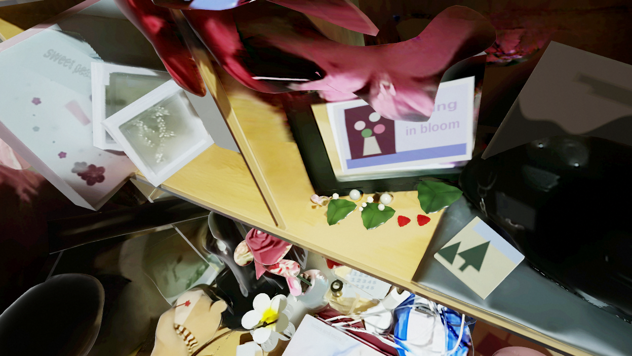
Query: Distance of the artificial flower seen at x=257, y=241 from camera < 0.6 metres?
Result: Yes.
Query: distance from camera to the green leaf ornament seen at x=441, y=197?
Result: About 0.266 metres.
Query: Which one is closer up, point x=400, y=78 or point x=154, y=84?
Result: Point x=400, y=78.
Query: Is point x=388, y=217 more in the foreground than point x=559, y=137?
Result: No.
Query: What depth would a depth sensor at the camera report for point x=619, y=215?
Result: About 0.161 metres.
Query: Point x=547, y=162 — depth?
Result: About 0.192 metres.
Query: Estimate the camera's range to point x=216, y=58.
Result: About 0.177 metres.
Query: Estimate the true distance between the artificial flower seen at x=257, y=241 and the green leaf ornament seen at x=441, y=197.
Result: About 0.239 metres.
